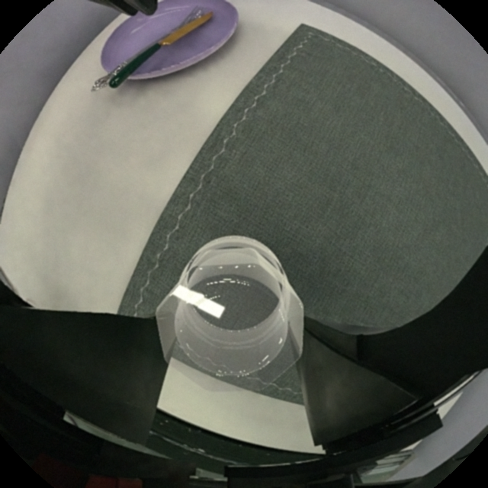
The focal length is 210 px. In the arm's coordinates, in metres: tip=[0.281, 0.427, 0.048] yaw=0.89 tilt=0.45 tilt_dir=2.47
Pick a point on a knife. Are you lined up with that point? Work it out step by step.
Knife: at (155, 48)
Where the gripper would land: (238, 274)
Offset right in the image ≈ -0.101 m
Offset up in the image ≈ 0.269 m
Image right, in the arm's axes = (cos(yaw), sin(yaw)) = (cos(0.89), sin(0.89)) = (0.629, 0.777)
Image up, in the arm's axes = (-sin(yaw), cos(yaw)) = (-0.777, 0.629)
Move = offset right × image right + offset up × image up = -0.101 × (0.629, 0.777) + 0.269 × (-0.777, 0.629) = (-0.273, 0.091) m
New position = tip + move = (0.281, 0.427) + (-0.273, 0.091) = (0.008, 0.518) m
Distance to move = √((-0.273)² + 0.091²) = 0.288 m
Lined up (within 0.02 m)? 0.288 ≥ 0.02, so no
